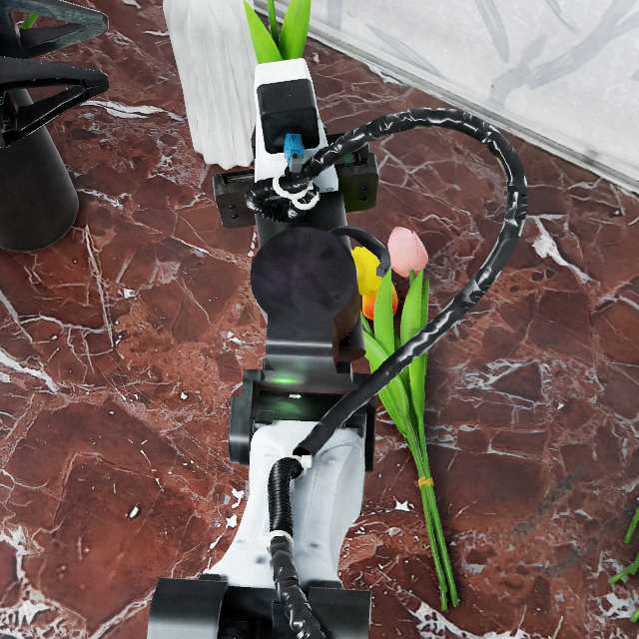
Prompt: how far past the point at (197, 623) is the point at (544, 369), depth-wise
Answer in millimeters.
Response: Roughly 548 millimeters

Prompt: How far is the point at (487, 243) from me, looking through this camera in millimeters?
Response: Roughly 1086 millimeters

Prompt: Is the point at (473, 589) or the point at (82, 201) the nearer one?
Response: The point at (473, 589)

